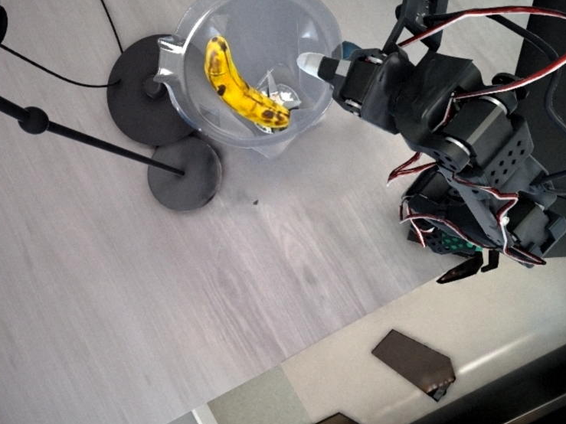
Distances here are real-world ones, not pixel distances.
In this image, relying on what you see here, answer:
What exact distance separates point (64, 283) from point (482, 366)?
1.19 meters

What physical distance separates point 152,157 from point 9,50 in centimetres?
24.9

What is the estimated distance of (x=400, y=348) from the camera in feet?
4.22

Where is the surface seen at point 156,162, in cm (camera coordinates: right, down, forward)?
(-16.4, -6.4, 52.6)

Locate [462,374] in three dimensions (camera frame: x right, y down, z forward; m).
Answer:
(0.542, 0.494, 1.275)

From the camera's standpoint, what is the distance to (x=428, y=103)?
0.916ft

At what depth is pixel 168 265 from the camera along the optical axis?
641 mm

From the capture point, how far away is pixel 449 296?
4.229 feet

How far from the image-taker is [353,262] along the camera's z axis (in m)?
0.60

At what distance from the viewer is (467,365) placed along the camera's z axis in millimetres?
1274

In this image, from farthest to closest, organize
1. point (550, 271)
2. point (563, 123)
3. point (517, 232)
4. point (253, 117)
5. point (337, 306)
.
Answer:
point (550, 271), point (337, 306), point (253, 117), point (517, 232), point (563, 123)

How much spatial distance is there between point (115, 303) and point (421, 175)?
49.8 cm

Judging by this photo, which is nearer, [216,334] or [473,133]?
[473,133]

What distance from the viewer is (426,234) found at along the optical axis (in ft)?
1.86

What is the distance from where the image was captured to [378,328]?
1.31 metres

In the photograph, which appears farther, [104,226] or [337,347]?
[337,347]

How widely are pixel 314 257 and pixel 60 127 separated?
38.4cm
